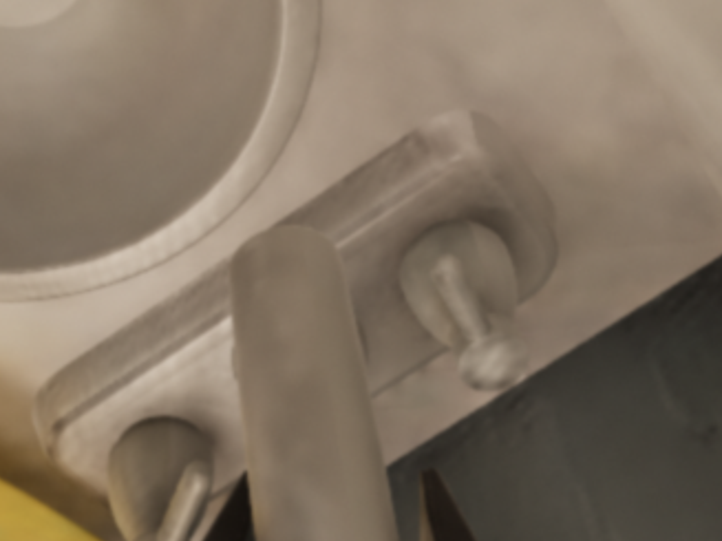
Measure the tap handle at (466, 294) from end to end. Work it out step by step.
Physical span ≈ 4.6 cm
Edge pixels: (432, 225), (511, 384)
Apparent span = sqrt((511 - 432)^2 + (384 - 225)^2) = 178 px
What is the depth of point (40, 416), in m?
0.29
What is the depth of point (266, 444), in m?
0.14
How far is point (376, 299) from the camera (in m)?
0.28
